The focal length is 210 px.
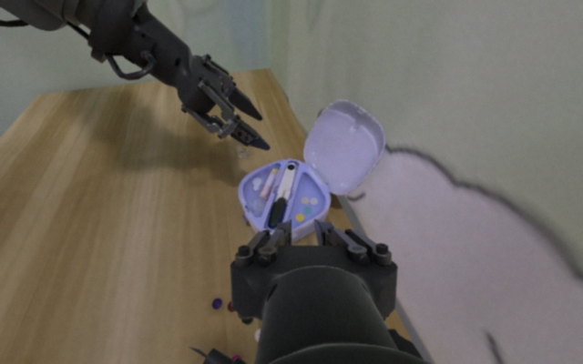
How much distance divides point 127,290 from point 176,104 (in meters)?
0.418

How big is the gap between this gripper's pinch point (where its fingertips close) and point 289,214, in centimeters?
4.1

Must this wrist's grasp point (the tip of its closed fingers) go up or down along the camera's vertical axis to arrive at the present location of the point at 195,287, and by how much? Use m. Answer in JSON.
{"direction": "down", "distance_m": 0.084}

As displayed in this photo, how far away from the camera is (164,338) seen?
0.223 metres

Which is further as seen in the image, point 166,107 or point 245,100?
point 166,107

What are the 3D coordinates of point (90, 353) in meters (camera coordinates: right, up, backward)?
(-0.210, -0.179, -0.216)

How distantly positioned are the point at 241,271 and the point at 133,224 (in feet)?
0.948

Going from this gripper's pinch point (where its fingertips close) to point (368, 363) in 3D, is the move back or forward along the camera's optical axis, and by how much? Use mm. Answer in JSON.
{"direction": "back", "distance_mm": 195}

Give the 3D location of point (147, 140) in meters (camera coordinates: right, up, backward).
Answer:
(-0.295, 0.085, -0.422)

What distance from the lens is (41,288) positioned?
254 millimetres

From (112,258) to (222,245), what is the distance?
5.69 inches

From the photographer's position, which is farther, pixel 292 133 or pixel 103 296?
pixel 292 133

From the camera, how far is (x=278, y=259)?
0.120 metres

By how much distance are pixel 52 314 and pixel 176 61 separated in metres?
0.318

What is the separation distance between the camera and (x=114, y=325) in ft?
0.757

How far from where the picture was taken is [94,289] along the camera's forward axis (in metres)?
0.253

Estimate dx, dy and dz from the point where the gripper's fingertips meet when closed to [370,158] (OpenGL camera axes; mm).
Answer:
(87, 75, -30)

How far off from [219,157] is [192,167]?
0.163ft

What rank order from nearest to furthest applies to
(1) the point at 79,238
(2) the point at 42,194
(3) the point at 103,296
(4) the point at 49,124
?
(3) the point at 103,296 → (1) the point at 79,238 → (2) the point at 42,194 → (4) the point at 49,124

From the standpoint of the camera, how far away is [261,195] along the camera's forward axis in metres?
0.285

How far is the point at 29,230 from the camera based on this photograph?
301 millimetres

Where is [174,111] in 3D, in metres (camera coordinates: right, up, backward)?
(-0.275, 0.166, -0.485)

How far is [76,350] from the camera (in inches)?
8.55

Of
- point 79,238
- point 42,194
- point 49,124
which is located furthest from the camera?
point 49,124

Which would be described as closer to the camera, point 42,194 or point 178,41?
point 178,41

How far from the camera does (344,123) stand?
0.948 feet

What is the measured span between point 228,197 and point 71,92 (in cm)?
57.7
